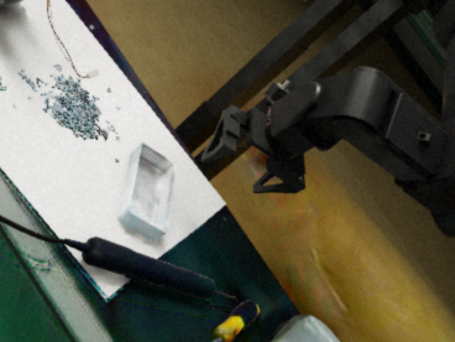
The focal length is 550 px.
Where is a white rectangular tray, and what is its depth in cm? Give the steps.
Location: (156, 176)
Opposite edges: (123, 186), (171, 196)
Size in pixels = sqrt((171 - 123)^2 + (196 - 186)^2) = 49 px
Actual size ≈ 7.2 cm
Distance = focal length * actual size / size in pixels = 550 * 7.2 / 49 = 80.8 cm
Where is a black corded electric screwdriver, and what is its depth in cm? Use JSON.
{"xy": [115, 254], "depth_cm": 65.4}
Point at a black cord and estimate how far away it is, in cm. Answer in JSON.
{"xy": [21, 229], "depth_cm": 60.1}
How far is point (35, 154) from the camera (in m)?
0.695
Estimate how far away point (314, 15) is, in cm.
120.2
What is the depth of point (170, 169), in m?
0.849
